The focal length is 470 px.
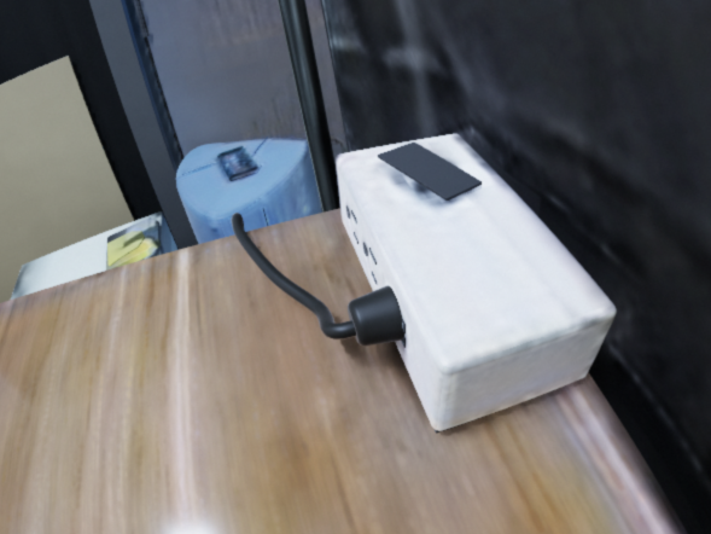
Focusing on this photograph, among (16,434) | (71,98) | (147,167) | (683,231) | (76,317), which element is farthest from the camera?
(147,167)

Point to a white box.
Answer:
(456, 263)

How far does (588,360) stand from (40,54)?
4.821ft

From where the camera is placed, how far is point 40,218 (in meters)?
1.332

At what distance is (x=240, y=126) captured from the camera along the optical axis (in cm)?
145.3

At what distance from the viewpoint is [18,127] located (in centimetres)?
112.5

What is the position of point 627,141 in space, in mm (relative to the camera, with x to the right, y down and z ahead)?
(100, -47, 151)

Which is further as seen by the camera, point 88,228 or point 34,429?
point 88,228

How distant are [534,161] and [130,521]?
0.774 feet

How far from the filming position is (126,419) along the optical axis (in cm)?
18.6

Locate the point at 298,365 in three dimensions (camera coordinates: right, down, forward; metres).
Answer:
(-0.025, 0.043, 0.201)

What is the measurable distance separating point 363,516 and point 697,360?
139mm

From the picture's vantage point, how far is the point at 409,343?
17.2 centimetres

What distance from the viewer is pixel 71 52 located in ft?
3.537

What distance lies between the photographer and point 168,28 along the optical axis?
1179 mm

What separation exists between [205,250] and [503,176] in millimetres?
173

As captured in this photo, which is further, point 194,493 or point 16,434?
point 16,434

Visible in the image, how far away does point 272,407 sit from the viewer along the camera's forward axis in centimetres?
18.7
